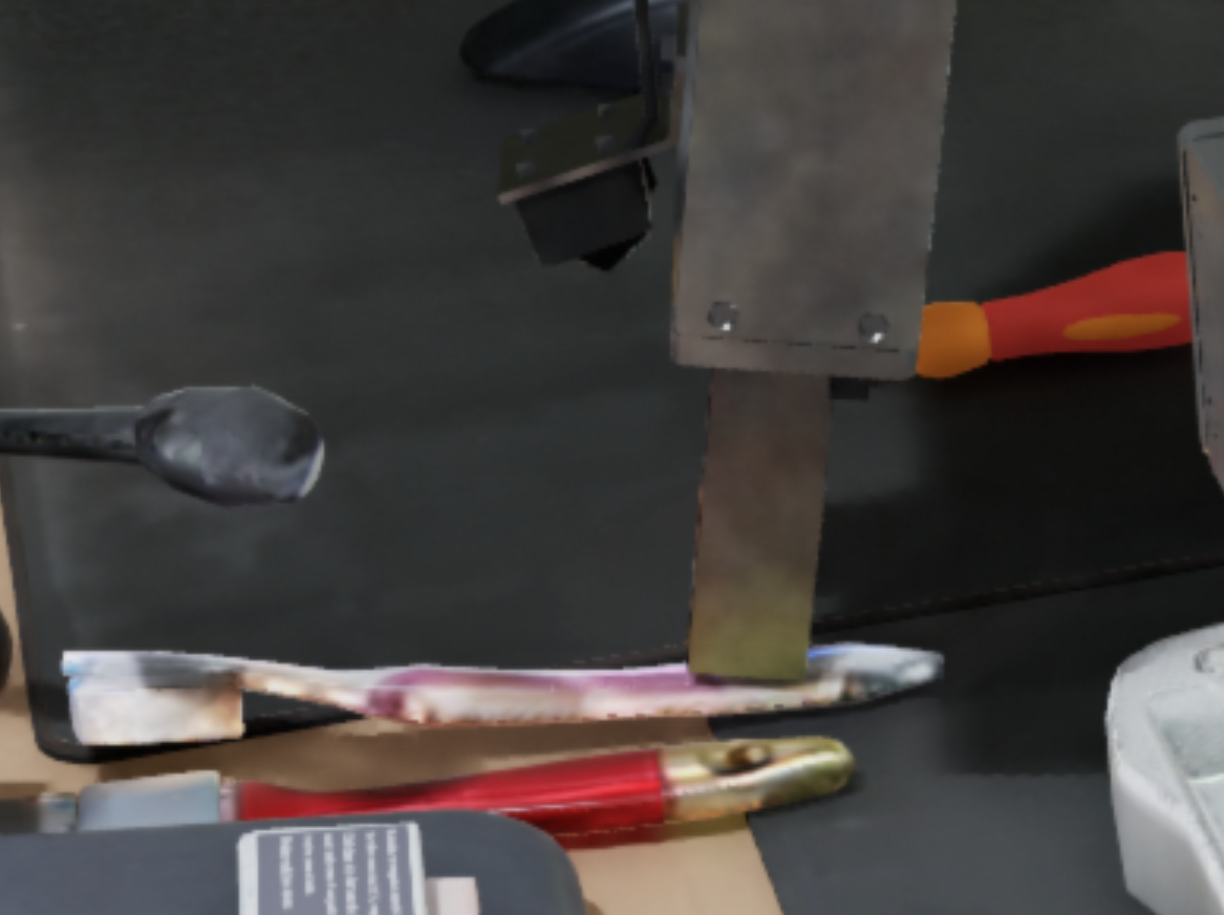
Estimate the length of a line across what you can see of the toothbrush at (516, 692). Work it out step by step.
True size ≈ 16.9 cm
Endpoints: (69, 698), (911, 688)
Size in the image = √((911 − 69)² + (698 − 688)²) = 842 px
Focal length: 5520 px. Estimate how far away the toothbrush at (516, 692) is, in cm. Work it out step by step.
Depth = focal length × true size ÷ size in the image = 5520 × 16.9 ÷ 842 = 110.8 cm
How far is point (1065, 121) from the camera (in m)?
1.348
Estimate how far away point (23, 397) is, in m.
1.283
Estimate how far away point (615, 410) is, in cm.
123.8
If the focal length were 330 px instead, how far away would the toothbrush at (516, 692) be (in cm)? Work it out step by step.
Depth = focal length × true size ÷ size in the image = 330 × 16.9 ÷ 842 = 6.6 cm
